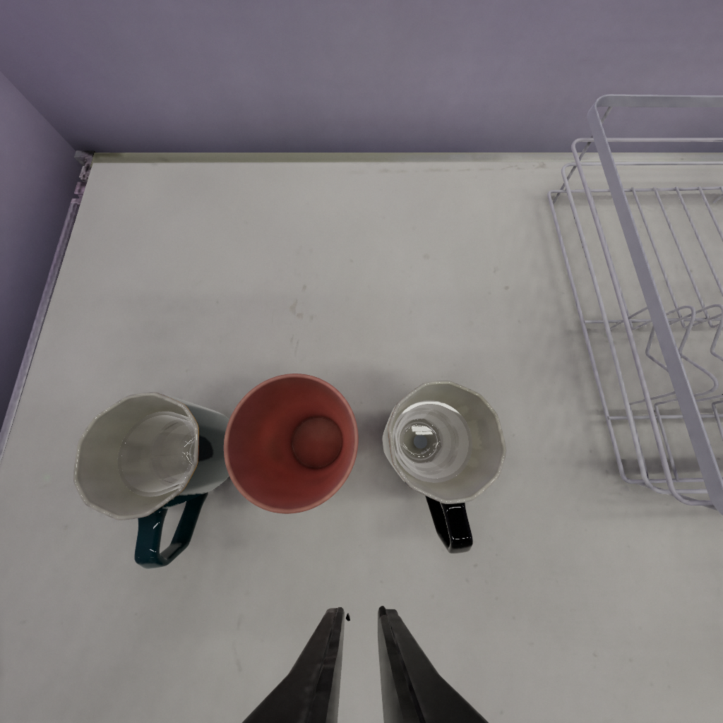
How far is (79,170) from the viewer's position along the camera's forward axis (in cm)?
44.5

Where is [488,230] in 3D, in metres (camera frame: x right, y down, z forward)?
(0.174, -0.178, 0.393)

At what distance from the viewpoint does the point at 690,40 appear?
1.078 ft

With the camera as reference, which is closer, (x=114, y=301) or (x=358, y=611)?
(x=358, y=611)

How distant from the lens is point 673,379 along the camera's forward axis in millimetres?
223

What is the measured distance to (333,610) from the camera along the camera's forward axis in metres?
0.09

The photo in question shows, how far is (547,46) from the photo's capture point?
33.1cm

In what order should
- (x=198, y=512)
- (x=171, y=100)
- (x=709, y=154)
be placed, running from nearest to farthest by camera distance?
(x=198, y=512), (x=171, y=100), (x=709, y=154)

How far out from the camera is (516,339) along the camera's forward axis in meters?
0.35

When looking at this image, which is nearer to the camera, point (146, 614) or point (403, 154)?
point (146, 614)

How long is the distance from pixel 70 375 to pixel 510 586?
1.695 feet

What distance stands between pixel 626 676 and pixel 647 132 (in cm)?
66.9

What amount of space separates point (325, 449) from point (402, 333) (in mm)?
161

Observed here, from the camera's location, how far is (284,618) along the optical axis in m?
0.27

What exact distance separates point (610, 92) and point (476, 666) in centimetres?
67.3

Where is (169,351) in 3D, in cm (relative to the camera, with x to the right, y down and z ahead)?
(-22.5, -1.2, 33.8)

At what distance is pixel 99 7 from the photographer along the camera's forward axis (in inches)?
11.70
